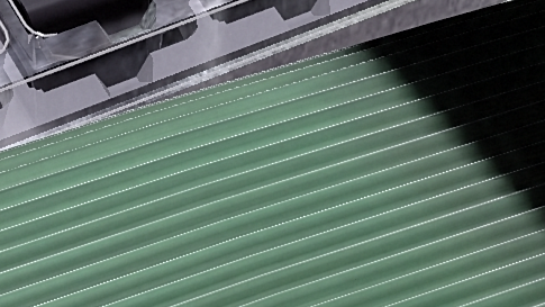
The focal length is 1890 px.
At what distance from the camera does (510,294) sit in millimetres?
374

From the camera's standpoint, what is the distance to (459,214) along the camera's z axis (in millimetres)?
394

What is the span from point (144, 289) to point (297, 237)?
0.113ft

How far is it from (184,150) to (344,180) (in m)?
0.037

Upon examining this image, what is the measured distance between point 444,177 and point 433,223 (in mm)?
16

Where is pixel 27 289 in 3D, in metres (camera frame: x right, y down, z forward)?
(-0.049, 0.027, 0.379)

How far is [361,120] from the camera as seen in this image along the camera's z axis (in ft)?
1.378

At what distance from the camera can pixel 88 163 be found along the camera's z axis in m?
0.411

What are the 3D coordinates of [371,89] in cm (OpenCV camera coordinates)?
(2.2, -1.5, 43.1)

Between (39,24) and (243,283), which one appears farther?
(39,24)

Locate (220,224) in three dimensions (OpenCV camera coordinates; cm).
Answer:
(-1.1, 1.5, 39.3)

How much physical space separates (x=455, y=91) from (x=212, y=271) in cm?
8.0

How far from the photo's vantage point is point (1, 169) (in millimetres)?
414

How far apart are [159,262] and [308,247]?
31 mm

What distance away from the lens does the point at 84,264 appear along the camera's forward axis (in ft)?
1.269

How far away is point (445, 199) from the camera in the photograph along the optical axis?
15.66 inches

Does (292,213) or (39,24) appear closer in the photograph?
(292,213)

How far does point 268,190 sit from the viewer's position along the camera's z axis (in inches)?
15.80

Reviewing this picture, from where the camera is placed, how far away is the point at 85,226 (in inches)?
15.51

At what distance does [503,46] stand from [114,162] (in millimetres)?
98
